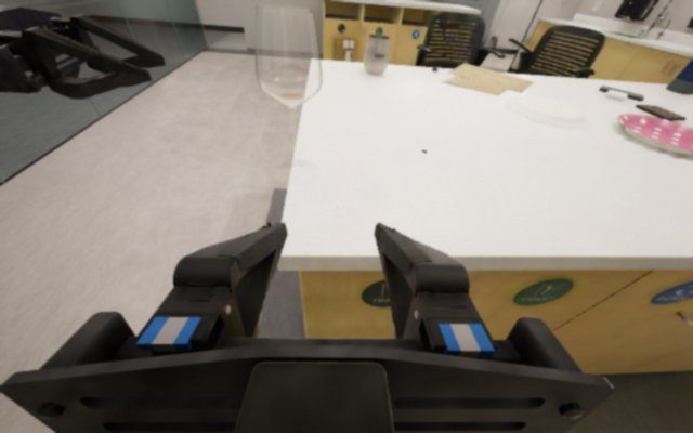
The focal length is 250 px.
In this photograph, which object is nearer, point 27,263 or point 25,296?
point 25,296

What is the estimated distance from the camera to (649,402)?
1036mm

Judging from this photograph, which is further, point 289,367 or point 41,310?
point 41,310

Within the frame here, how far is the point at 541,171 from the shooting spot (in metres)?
0.51

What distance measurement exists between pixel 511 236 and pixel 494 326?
1.077 ft

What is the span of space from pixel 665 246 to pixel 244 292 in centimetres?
59.0

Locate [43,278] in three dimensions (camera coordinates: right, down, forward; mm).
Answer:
(-1467, 302, 1218)

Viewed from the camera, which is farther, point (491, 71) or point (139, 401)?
point (491, 71)

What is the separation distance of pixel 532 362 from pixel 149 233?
1.83 m

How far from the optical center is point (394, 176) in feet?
1.50

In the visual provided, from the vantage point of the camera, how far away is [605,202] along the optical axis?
1.471 ft

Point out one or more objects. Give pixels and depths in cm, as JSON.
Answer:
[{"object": "black seat", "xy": [427, 50], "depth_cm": 170.6}, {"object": "metal mug", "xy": [377, 56], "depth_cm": 84.1}, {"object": "wine glass", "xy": [285, 29], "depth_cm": 27.2}, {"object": "pink polka dot plate", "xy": [664, 129], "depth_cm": 71.6}, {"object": "white plate", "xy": [562, 110], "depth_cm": 72.6}, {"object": "brown paper packet", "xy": [465, 82], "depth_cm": 90.6}]

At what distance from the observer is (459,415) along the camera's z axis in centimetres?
6.9

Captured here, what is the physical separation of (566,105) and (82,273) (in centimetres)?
213.5

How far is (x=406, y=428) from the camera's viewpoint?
7.5 cm

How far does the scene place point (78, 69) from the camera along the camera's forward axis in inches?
12.71

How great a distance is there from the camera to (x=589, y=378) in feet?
0.21

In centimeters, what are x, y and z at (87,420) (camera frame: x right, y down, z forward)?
(-7.0, 5.5, 6.8)
